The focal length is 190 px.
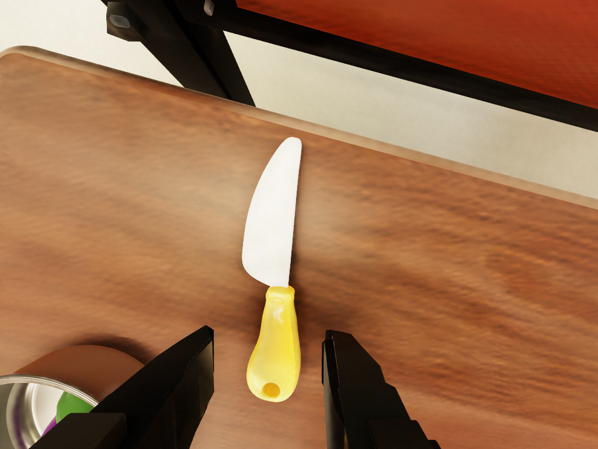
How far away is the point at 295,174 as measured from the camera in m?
0.091

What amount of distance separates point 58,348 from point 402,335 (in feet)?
0.634

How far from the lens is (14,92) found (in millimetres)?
94

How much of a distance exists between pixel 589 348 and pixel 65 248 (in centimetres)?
29.2

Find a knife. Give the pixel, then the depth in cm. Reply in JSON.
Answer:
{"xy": [269, 231], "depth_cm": 9.3}

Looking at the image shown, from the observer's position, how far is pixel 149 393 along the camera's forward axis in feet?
0.154

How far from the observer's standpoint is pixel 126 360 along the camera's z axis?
3.86 inches

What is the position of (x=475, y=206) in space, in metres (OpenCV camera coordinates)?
(0.091, -0.009, 0.097)

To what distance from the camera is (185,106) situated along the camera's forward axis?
0.307 ft

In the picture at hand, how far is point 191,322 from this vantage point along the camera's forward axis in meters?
0.103

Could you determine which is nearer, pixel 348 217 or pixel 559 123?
pixel 348 217

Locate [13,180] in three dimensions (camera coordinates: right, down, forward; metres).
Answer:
(-0.149, -0.023, 0.097)

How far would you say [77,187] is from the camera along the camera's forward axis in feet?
0.319

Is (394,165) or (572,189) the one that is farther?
(572,189)

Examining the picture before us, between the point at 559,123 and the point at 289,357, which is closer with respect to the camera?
the point at 289,357

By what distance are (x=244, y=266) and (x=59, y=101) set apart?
0.125 m

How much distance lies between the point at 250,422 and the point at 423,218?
15.1 centimetres

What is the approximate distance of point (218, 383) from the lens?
0.106 meters
